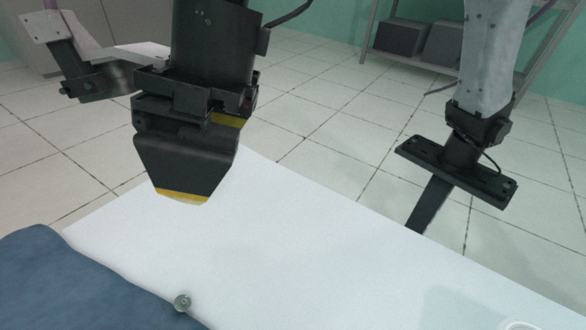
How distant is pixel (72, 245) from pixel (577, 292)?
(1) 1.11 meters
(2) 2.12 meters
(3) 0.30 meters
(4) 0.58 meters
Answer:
1
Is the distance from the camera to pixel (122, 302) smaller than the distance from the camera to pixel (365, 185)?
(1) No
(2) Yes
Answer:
2
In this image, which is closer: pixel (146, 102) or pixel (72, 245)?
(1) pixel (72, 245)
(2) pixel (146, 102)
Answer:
2
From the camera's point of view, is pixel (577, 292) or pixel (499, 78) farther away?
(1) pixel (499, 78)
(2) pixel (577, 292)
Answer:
2
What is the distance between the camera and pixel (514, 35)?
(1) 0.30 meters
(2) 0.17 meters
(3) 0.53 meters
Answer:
1
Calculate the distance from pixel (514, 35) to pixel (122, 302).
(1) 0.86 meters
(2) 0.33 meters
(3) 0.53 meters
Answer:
3
